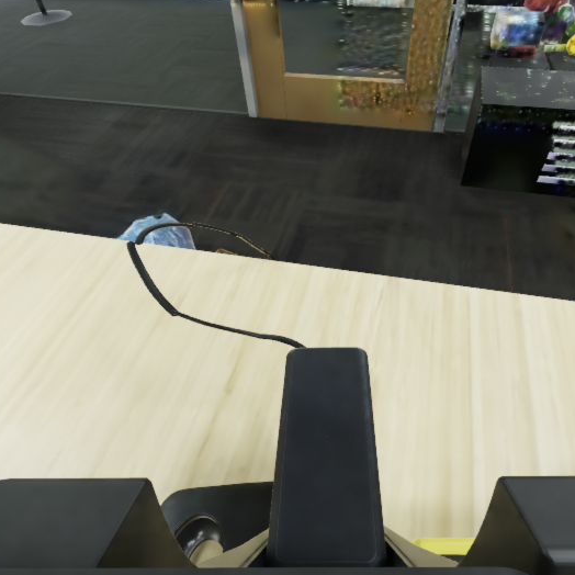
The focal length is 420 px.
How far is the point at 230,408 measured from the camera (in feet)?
0.874

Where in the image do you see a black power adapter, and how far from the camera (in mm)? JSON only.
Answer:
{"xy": [337, 480], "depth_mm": 116}

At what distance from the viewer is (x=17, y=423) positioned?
0.274 metres

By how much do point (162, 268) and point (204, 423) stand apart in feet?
0.476

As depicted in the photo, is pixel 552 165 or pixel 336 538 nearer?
pixel 336 538

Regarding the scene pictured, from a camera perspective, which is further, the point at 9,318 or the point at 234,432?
the point at 9,318

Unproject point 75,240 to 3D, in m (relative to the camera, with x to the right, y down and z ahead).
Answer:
(-0.183, -0.041, 0.388)

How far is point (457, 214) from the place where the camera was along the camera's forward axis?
1653 mm

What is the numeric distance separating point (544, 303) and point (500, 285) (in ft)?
3.995

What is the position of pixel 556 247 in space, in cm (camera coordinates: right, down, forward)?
(99.1, -14.8, 148.2)

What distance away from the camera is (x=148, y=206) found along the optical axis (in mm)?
1866

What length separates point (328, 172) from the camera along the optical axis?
75.69 inches

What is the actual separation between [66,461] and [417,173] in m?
1.857

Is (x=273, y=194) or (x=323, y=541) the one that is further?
(x=273, y=194)

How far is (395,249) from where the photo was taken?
5.098ft

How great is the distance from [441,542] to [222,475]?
0.121 metres

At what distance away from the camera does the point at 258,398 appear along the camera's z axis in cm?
26.9

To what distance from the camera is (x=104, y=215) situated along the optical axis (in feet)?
6.072
